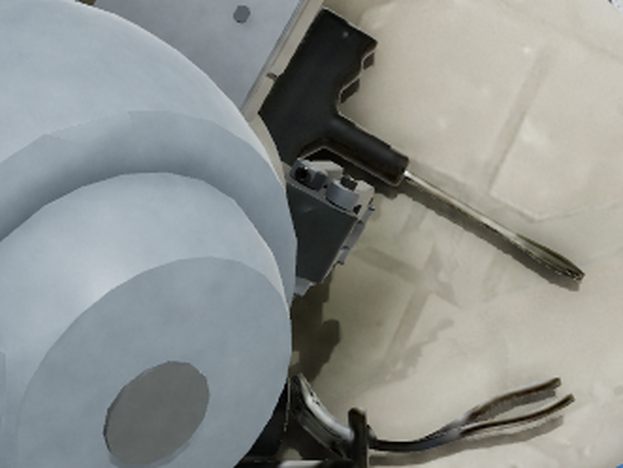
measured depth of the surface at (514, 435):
55.1 cm.
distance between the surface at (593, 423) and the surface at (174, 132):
36.5 cm.
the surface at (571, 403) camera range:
53.7 cm.
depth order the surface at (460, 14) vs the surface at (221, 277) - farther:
The surface at (460, 14).
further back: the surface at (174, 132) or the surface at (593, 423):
The surface at (593, 423).
